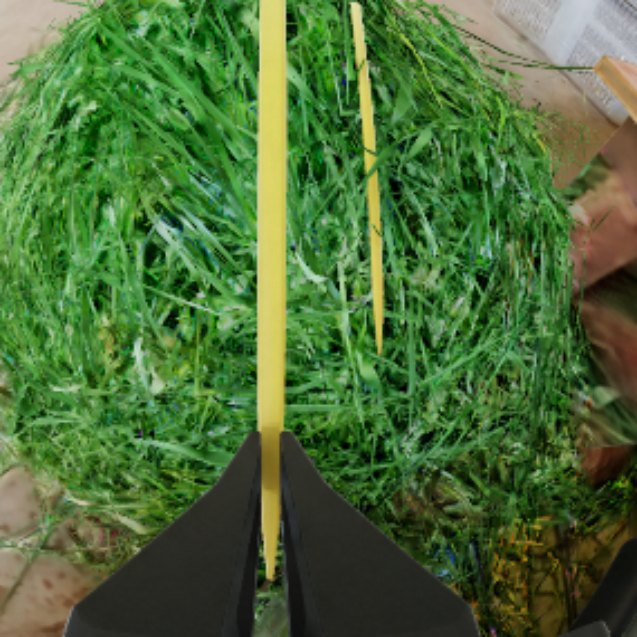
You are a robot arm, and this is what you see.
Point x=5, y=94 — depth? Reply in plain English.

Seen from the camera, point x=5, y=94 lies at a depth of 541 mm.

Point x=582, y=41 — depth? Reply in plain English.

Seen from the camera, point x=582, y=41 lies at a depth of 581 mm.

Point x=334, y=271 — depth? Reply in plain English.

Seen from the camera, point x=334, y=271 lies at a depth of 289 mm.

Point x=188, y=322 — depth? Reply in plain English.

Seen from the camera, point x=188, y=322 lies at a depth of 305 mm.

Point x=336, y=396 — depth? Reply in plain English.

Seen from the camera, point x=336, y=396 lies at a depth of 335 mm.

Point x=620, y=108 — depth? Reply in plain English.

Seen from the camera, point x=620, y=108 lies at a depth of 598 mm.

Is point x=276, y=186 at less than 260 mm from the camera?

Yes

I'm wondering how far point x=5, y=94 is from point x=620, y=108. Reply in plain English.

The vector from point x=620, y=108 to point x=5, y=94 has a length of 1168 mm.

